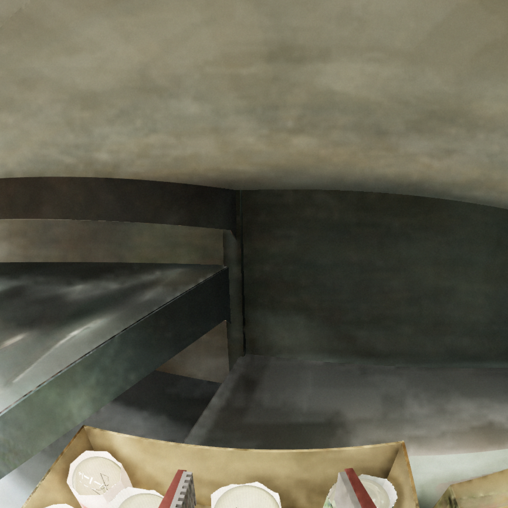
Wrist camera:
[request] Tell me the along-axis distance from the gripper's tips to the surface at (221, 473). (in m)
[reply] about 0.096 m
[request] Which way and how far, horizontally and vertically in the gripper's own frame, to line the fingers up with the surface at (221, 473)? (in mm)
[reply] 34 mm to the left and 68 mm down
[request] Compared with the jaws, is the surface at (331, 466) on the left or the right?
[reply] right
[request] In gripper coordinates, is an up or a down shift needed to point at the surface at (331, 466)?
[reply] down
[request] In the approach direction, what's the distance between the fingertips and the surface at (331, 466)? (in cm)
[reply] about 8.6 cm
